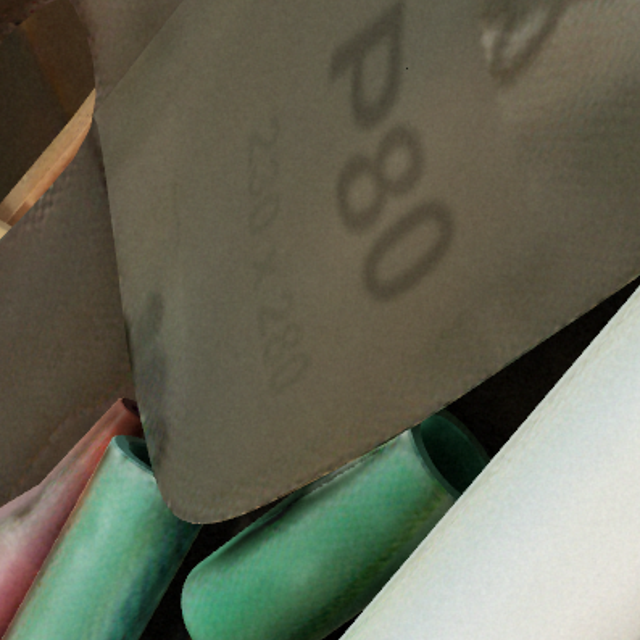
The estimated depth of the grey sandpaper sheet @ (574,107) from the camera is three hundred seventy-nine millimetres.
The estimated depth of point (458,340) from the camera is three hundred eighty-two millimetres.
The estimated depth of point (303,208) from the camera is four hundred seven millimetres.
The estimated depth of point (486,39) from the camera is three hundred ninety-three millimetres.
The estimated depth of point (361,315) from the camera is three hundred ninety-three millimetres.
